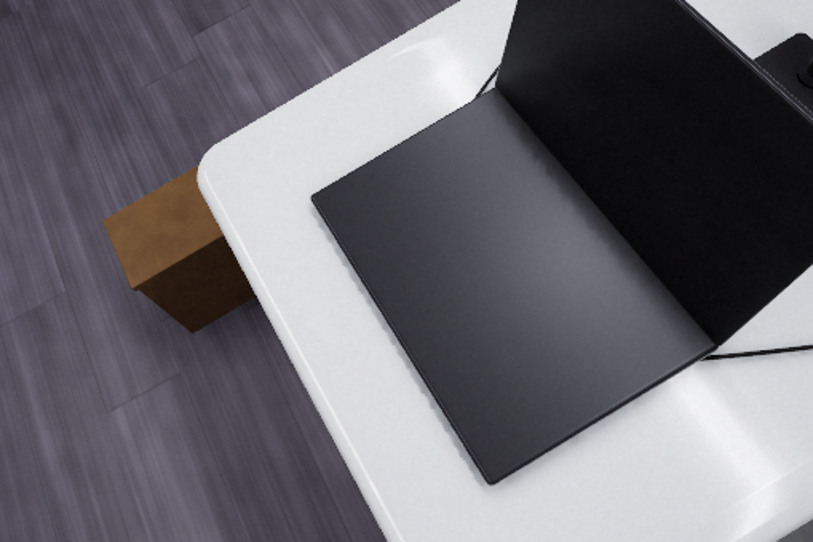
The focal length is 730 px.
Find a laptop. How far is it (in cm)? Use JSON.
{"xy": [503, 286], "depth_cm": 76.1}
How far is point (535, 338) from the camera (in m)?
0.732
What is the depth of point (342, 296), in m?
0.816
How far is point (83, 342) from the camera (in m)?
1.735
